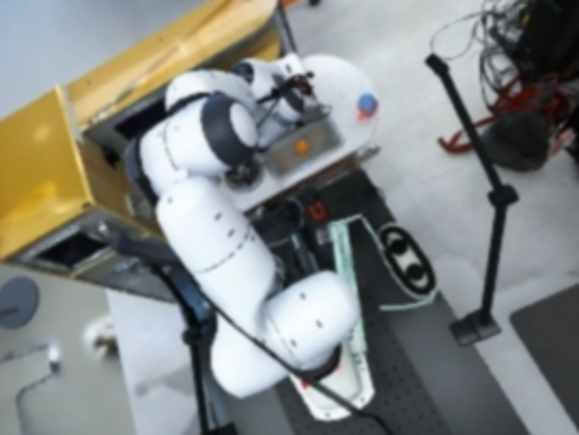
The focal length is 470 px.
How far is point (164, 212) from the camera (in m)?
0.618
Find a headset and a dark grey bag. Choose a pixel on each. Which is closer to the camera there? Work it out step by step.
Headset: pixel (412, 259), depth: about 103.8 cm
Dark grey bag: pixel (528, 121), depth: about 151.9 cm
Depths: 103.8 < 151.9
Closer: headset
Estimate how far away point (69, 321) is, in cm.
208.4
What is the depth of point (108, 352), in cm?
197.5
